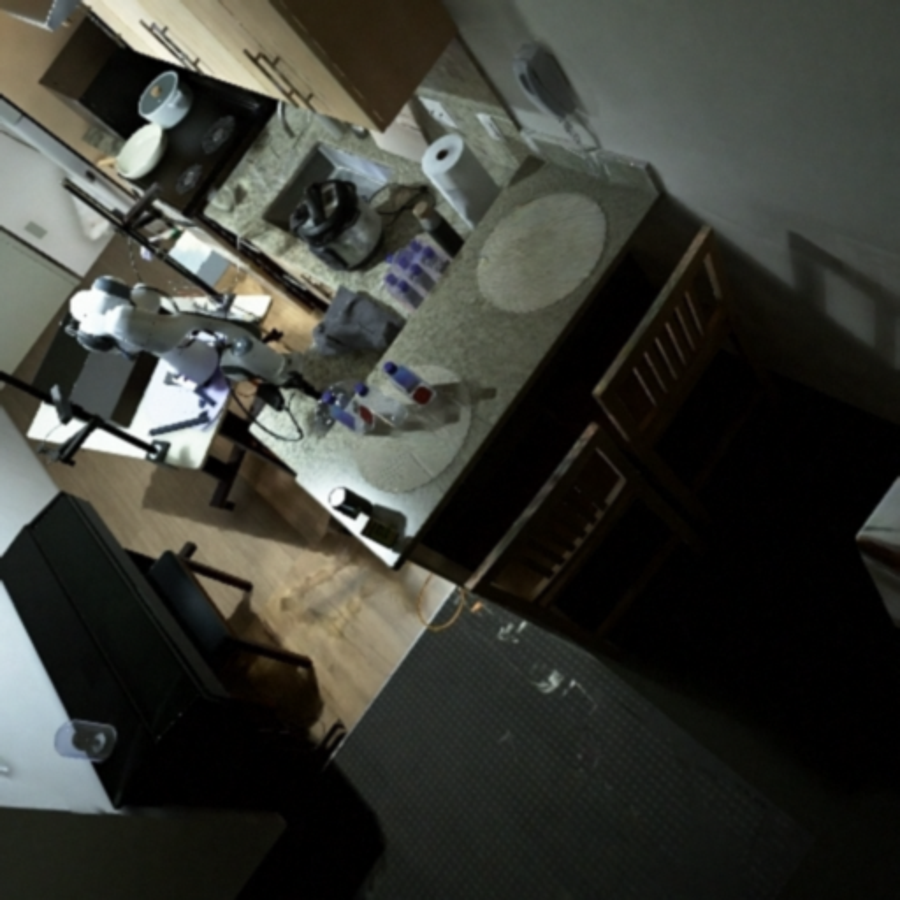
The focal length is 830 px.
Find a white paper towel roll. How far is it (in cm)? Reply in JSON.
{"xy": [459, 166], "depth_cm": 237.2}
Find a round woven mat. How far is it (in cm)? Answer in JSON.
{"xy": [549, 225], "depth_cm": 229.4}
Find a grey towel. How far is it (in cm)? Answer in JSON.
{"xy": [354, 331], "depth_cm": 262.5}
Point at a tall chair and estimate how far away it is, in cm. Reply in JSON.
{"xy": [654, 366], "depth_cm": 202.2}
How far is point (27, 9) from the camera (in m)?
3.121
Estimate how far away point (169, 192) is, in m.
3.662
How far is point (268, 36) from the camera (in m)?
1.963
